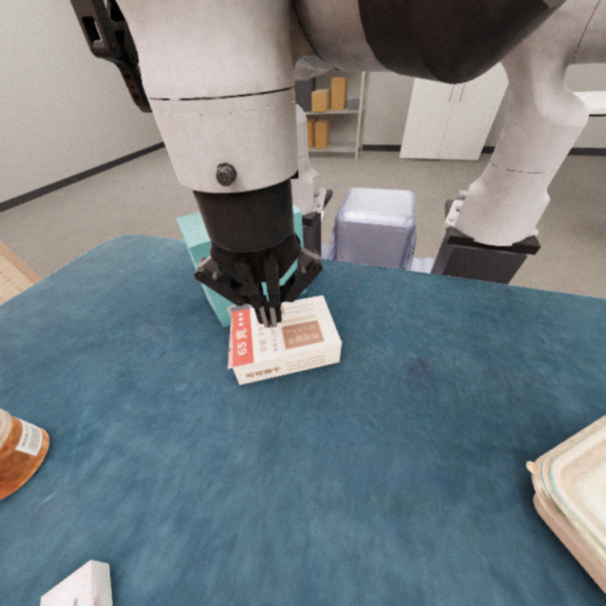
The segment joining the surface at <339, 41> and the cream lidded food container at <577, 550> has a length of 416 mm.
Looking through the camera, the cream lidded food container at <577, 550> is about 207 mm away.
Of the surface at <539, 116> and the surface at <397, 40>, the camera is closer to the surface at <397, 40>.
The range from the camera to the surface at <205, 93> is 119 mm.
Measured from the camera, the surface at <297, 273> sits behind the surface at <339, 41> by 126 mm.
